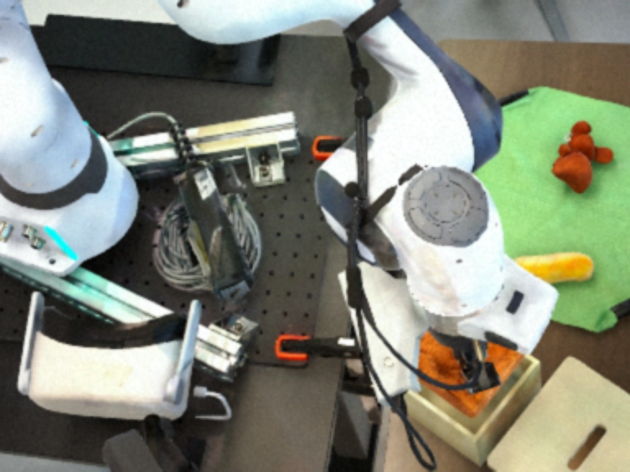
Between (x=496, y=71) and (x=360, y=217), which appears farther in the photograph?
(x=496, y=71)

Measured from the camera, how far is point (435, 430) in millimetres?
1599

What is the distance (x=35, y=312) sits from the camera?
5.223 ft

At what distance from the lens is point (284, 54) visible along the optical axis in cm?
187.2

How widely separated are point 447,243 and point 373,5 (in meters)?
0.212

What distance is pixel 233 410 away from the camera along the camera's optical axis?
1.663 meters

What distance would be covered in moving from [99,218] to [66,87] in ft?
0.964

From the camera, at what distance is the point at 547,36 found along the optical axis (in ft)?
8.770

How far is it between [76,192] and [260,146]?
0.251 meters

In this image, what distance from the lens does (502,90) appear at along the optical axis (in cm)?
180.3

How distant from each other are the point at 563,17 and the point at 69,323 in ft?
4.697

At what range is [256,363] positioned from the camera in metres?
1.676

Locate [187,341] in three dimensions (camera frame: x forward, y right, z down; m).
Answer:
(1.541, -0.136, 0.113)

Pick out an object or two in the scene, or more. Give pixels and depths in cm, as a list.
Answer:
- headset (163, 358): 153.5 cm
- reddish-brown plush toy (579, 177): 169.3 cm
- black rectangular slab (87, 49): 191.8 cm
- black gadget (235, 277): 167.2 cm

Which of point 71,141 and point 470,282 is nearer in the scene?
point 470,282

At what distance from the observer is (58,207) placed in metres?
1.627

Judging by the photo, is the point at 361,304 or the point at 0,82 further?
the point at 0,82

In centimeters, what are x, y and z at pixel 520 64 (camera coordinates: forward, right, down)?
(181.6, 25.9, -21.5)
